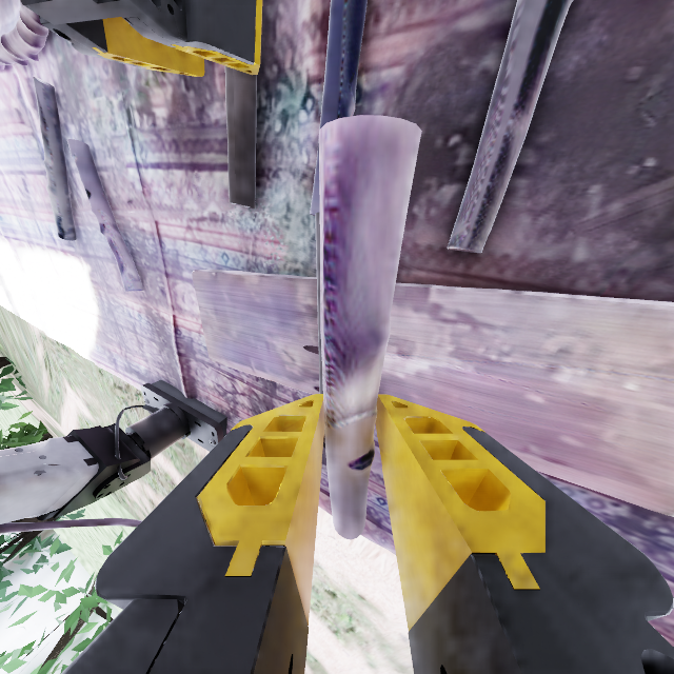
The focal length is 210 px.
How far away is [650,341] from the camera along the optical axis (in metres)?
0.104

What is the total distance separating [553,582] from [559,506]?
0.050 ft

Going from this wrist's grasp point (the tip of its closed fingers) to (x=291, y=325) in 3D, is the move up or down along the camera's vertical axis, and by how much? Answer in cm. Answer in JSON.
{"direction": "up", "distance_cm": 4.0}

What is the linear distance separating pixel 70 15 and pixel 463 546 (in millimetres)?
226

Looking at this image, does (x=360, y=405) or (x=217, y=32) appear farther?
(x=217, y=32)

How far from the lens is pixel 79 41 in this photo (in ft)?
0.365

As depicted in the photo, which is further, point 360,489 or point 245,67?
point 245,67

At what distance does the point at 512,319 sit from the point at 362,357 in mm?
118

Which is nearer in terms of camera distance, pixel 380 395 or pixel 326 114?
pixel 380 395

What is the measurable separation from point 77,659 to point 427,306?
15.8 cm

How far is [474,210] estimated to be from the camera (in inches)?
4.63

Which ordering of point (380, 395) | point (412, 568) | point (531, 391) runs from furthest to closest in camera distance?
point (531, 391) → point (380, 395) → point (412, 568)

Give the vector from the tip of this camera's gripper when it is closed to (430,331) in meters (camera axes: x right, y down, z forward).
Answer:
(0.060, -0.034, 0.051)

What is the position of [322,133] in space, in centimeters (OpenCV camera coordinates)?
(-0.3, -4.2, 4.2)

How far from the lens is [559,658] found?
0.075 ft

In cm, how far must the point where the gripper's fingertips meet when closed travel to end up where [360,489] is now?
4.5

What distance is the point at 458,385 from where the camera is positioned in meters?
0.150

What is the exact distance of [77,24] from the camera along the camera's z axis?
4.10 inches

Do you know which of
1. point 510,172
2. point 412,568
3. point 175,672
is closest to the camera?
point 175,672

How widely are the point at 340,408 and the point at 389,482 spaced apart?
3.2cm

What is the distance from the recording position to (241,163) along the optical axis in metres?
0.172

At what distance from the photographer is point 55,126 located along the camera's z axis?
0.282 m

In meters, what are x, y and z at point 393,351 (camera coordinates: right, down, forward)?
(0.044, 0.011, 0.162)

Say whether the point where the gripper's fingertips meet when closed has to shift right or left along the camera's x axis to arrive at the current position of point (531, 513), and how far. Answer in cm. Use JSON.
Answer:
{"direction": "right", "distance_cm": 2.8}

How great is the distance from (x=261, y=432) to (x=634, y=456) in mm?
212

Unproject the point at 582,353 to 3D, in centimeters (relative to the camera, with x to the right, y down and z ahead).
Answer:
(13.8, 0.9, 11.6)

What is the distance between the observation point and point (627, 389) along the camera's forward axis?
113 millimetres
